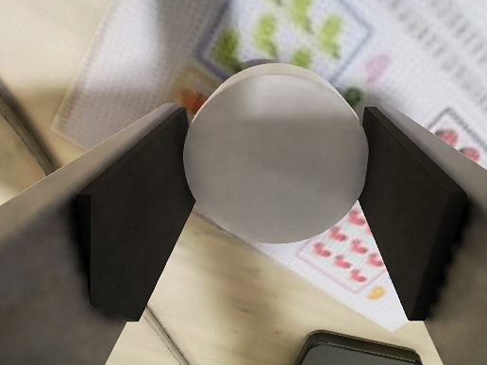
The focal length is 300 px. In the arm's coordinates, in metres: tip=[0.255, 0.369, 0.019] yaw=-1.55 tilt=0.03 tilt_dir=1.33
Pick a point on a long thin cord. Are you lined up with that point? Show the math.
Long thin cord: pixel (11, 120)
Spot straight below the gripper: (281, 117)
Offset right in the image ≈ -0.114 m
Offset up in the image ≈ -0.001 m
Image right, in the arm's axes = (cos(yaw), sin(yaw)) = (cos(-1.55), sin(-1.55)) = (0.021, -1.000)
Image up, in the arm's axes = (-sin(yaw), cos(yaw)) = (1.000, 0.021)
Move = offset right × image right + offset up × image up = -0.114 × (0.021, -1.000) + (-0.001) × (1.000, 0.021) = (-0.003, 0.114) m
Goal = tip + move = (0.255, 0.369) + (-0.003, 0.114) = (0.252, 0.483) m
Distance to move = √((-0.003)² + 0.114²) = 0.114 m
Lined up (within 0.02 m)? 0.114 ≥ 0.02, so no
